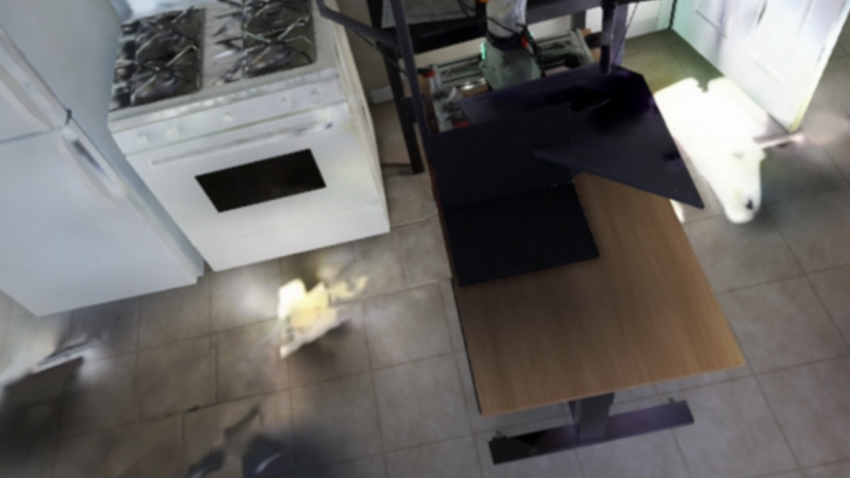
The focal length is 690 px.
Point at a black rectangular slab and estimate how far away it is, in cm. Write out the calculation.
Pixel: (495, 193)
Endpoints: (497, 118), (529, 272)
Size in pixels = √((529 − 497)² + (272 − 118)²) = 157 px
True size ≈ 40.7 cm
Distance = focal length × true size ÷ size in pixels = 690 × 40.7 ÷ 157 = 178.9 cm
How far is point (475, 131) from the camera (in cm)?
178.9
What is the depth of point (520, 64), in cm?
203.8
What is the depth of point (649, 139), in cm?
177.7
